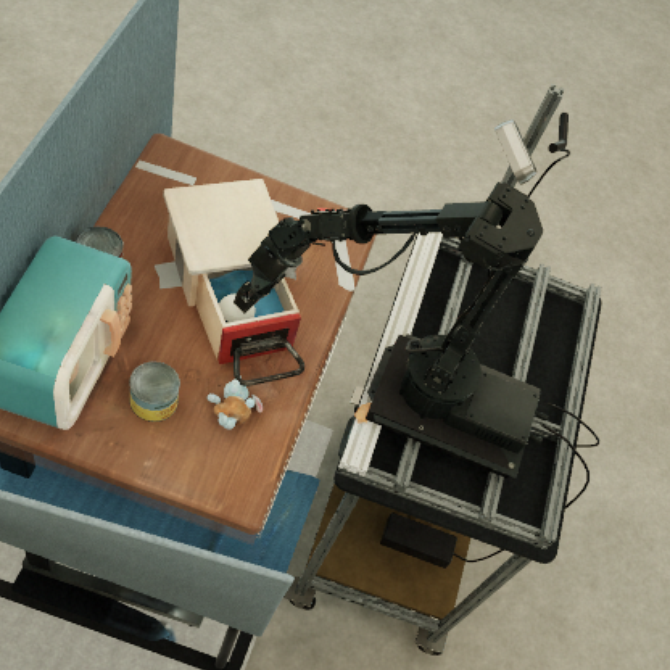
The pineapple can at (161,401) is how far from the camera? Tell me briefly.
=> Around 1.18 m.
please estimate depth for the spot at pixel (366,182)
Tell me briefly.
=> Approximately 2.46 m.
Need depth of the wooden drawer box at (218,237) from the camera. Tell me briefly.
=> Depth: 1.29 m.
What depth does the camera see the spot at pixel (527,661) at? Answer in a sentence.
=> It's about 1.82 m away.
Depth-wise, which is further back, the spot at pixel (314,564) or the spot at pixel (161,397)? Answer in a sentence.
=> I think the spot at pixel (314,564).
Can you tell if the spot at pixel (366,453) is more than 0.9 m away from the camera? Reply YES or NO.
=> YES
